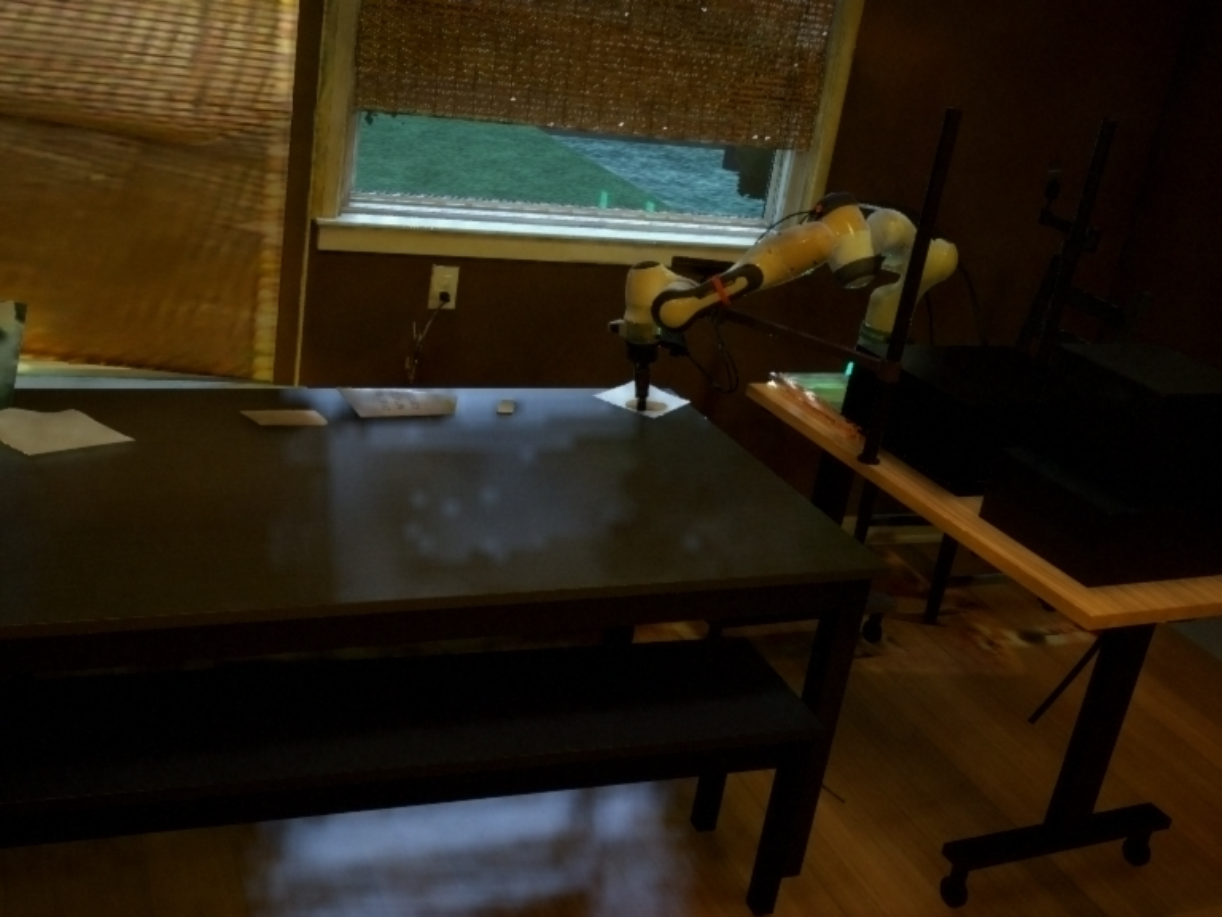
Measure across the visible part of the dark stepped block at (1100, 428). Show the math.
True size ≈ 49.7 cm
Opposite edges: (1100, 343), (1100, 587)
Size in the image = 587 - 343 = 244 px
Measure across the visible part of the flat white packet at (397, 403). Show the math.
True size ≈ 24.4 cm
Opposite edges: (348, 401), (456, 406)
Size in the image = sqrt((456 - 348)^2 + (406 - 401)^2) = 108 px
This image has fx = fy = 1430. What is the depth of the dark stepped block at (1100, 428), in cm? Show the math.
Depth = focal length * true size / size in the image = 1430 * 49.7 / 244 = 291.3 cm
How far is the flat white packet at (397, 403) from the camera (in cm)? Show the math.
Depth = focal length * true size / size in the image = 1430 * 24.4 / 108 = 323.1 cm
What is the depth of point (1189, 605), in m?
2.712
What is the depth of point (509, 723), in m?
2.561
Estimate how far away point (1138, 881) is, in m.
3.189
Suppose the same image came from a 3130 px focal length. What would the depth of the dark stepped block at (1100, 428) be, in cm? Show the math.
Depth = focal length * true size / size in the image = 3130 * 49.7 / 244 = 637.5 cm
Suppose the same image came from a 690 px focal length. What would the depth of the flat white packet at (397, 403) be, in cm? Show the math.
Depth = focal length * true size / size in the image = 690 * 24.4 / 108 = 155.9 cm
